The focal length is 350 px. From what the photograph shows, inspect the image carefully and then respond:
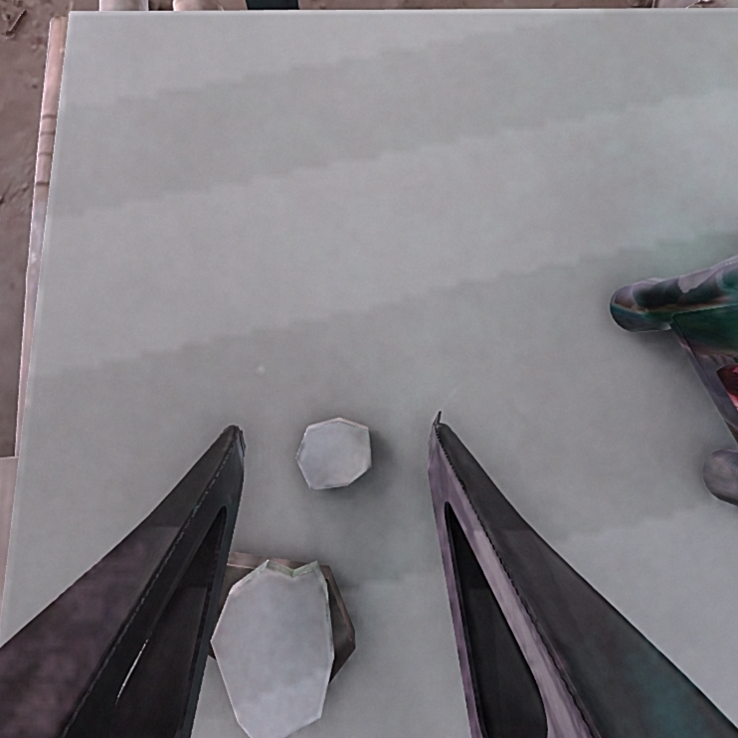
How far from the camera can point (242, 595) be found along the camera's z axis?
109 mm

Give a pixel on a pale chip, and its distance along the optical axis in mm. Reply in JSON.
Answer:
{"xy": [325, 455], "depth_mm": 115}

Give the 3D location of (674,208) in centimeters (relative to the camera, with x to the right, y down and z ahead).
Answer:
(11.3, -6.3, 12.9)

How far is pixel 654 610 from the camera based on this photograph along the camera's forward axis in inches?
5.22

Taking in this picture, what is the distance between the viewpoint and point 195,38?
0.367ft

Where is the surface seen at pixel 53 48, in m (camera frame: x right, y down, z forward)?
(-0.458, -0.465, 0.392)

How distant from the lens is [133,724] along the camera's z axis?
0.08 metres

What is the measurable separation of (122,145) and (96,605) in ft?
0.47

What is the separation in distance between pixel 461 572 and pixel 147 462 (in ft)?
0.33

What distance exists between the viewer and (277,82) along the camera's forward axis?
115mm

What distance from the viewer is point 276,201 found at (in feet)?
0.39

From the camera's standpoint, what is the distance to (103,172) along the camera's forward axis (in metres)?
0.11

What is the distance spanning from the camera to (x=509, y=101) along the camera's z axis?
123 mm

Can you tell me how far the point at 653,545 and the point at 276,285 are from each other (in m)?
0.15

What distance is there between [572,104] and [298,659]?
20.9 cm
